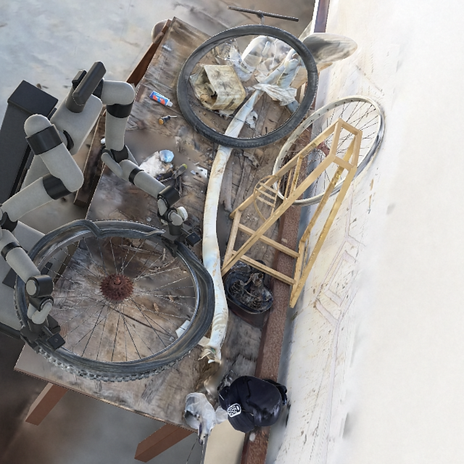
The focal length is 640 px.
Q1. Is the breadth of the black tire near (197, 124) smaller than 0.32 m?
A1. No

Q2. Camera-to-white wrapped pipe near (212, 350) range? Use metres.
A2. 2.33

Q3. What's the z-distance of the dark oval mass near (241, 286) from the camera? Use metres.
A3. 2.56

Q4. So how far away from us is the black tire near (197, 124) in this picture? Use metres.
A4. 2.97

